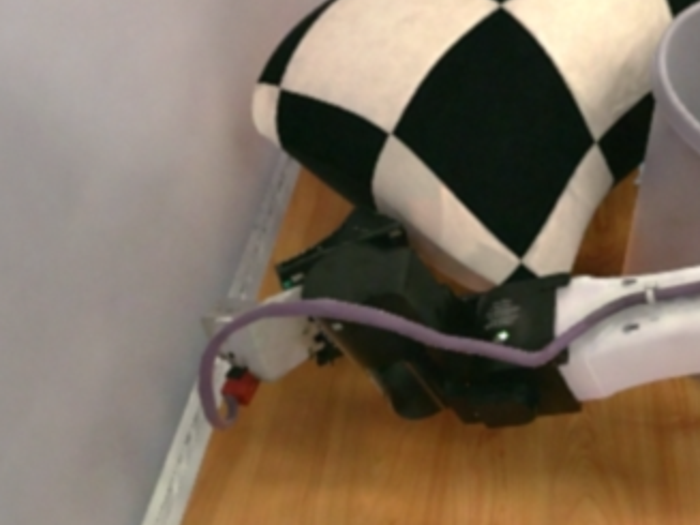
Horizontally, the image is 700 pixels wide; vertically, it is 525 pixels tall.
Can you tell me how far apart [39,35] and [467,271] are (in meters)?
0.31

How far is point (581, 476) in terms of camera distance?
605 mm

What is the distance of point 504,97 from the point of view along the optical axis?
59.2 cm

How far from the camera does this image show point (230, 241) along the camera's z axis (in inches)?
31.27

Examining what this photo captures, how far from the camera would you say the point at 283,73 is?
703 mm

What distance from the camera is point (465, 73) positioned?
597 mm

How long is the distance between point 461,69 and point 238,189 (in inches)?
11.75

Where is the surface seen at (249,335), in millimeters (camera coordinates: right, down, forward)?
(-64, 50, 522)

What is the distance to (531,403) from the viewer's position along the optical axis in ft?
1.40

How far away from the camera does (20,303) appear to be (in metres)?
0.47

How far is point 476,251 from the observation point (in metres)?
0.56

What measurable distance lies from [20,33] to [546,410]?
0.37 m

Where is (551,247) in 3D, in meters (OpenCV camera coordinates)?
(0.162, -0.012, 0.581)

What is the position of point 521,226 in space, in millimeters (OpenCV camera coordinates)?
(136, -28, 574)

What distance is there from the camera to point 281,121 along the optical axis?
2.270ft

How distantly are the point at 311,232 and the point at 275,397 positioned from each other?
0.20 m

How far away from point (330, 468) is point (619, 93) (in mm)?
407
